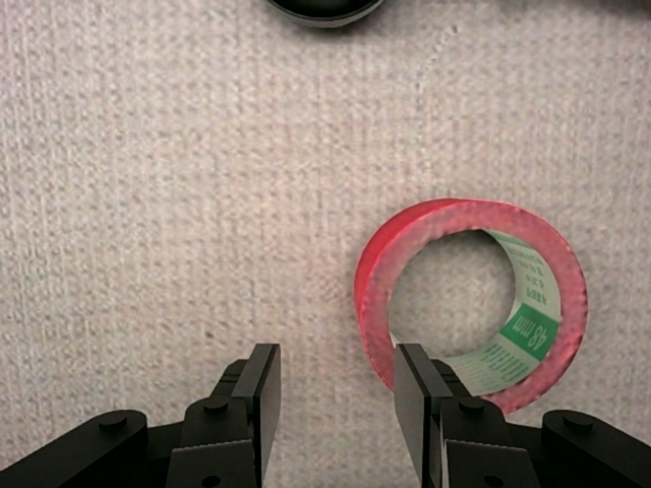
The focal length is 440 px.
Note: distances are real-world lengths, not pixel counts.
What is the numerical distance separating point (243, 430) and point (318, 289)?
15.7 centimetres

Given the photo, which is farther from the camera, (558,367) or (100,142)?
(100,142)

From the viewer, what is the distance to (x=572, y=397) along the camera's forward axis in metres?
0.25

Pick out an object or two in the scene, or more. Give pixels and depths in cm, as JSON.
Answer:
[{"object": "red tape roll", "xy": [516, 362], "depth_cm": 21.1}, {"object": "black container", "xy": [295, 17], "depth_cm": 20.7}]

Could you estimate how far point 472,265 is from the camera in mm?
237

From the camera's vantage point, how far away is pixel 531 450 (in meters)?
0.08

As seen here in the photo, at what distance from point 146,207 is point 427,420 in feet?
0.61

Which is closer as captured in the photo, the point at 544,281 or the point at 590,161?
the point at 544,281

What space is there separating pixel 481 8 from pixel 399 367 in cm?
18.8

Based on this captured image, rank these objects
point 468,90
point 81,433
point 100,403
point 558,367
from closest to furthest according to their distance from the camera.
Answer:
1. point 81,433
2. point 558,367
3. point 468,90
4. point 100,403

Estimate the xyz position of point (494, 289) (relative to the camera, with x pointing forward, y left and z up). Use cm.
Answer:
(23.9, -9.1, -2.4)

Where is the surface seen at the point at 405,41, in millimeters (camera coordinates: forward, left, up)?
(223, -40, 102)

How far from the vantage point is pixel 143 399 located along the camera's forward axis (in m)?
0.25

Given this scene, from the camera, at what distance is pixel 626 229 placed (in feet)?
0.77

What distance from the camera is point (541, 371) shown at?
19.7 cm

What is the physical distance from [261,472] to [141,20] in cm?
21.8

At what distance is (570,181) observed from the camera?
232 mm

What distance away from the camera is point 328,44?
0.22 meters
